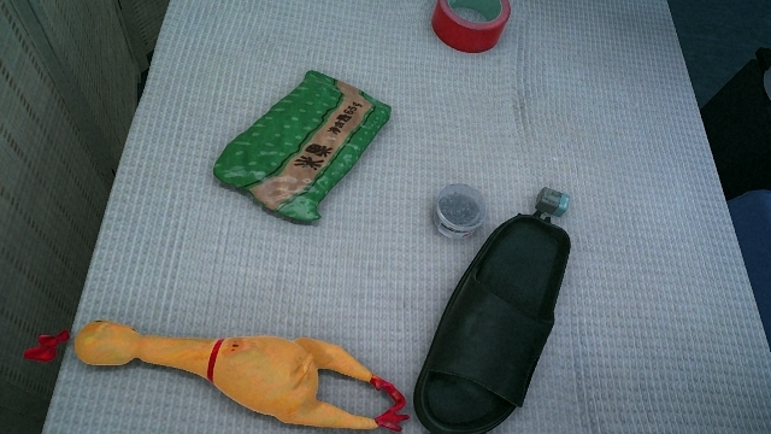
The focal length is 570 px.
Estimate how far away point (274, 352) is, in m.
0.52
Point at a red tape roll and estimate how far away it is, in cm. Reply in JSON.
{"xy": [489, 30], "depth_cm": 78.3}
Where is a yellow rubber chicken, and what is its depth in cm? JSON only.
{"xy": [269, 364], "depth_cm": 50.7}
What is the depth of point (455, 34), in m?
0.79
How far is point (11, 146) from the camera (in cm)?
75.7
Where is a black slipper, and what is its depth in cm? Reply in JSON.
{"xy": [454, 398], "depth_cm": 56.8}
